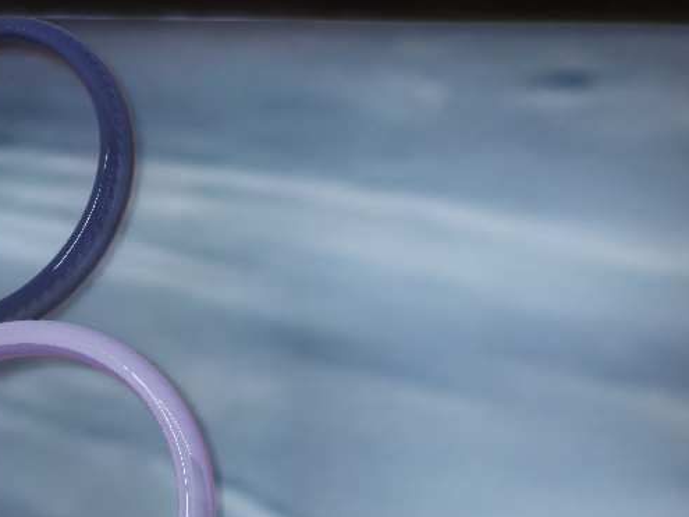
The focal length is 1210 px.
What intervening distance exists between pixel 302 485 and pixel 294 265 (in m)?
0.039

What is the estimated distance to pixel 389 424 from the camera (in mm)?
203

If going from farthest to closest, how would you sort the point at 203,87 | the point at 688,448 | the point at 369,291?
the point at 203,87
the point at 369,291
the point at 688,448

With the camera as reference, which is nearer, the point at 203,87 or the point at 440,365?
the point at 440,365

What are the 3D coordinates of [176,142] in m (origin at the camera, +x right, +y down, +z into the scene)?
(-0.032, -0.022, 0.231)

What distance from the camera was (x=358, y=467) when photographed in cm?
20.2

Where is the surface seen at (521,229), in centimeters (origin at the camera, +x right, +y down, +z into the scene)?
(3.0, -0.5, 20.9)

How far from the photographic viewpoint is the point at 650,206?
204 millimetres

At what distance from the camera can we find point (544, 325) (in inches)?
7.96

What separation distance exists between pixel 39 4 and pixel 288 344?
0.141 meters

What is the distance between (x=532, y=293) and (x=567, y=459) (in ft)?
0.093

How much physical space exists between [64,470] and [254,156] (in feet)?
0.220

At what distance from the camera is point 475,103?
21.8 centimetres

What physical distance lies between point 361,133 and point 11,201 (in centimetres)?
7.1

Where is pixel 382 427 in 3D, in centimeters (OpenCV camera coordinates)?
(0.6, 2.8, 20.3)

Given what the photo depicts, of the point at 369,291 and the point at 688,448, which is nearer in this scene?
the point at 688,448

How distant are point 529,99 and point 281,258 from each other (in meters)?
0.052

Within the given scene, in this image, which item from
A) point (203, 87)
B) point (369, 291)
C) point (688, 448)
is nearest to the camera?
point (688, 448)

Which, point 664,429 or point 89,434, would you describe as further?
point 89,434

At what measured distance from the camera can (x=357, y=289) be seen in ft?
0.697

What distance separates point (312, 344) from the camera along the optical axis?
0.211m

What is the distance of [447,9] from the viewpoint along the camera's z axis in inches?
2.68

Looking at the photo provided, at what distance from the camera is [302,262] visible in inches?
8.52
